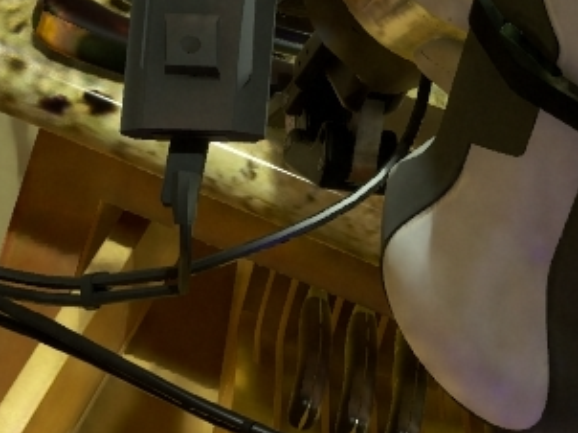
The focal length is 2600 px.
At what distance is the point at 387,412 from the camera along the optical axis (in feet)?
3.846

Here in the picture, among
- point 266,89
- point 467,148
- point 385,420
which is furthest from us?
point 385,420

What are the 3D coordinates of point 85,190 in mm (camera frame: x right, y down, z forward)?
(-90, -11, 1150)

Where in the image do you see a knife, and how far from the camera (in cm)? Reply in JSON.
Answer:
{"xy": [410, 378], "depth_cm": 115.0}

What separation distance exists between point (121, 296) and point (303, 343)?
12.03 inches

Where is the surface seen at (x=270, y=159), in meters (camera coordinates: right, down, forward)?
(-0.008, -0.023, 1.080)

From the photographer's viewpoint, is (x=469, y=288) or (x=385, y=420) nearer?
(x=469, y=288)

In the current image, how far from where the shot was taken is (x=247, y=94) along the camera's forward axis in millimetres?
824

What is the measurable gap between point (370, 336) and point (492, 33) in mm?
554

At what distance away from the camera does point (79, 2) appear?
1079 millimetres

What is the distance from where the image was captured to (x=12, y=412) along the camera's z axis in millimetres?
1023

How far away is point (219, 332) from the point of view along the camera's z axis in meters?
1.259

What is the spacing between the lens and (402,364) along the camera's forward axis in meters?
1.163

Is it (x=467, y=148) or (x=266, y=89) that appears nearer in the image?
(x=467, y=148)

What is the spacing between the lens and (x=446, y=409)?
1196 millimetres

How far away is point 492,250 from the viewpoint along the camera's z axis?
0.686 metres

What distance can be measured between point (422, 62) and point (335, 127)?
0.096m

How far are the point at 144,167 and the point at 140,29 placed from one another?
264 mm
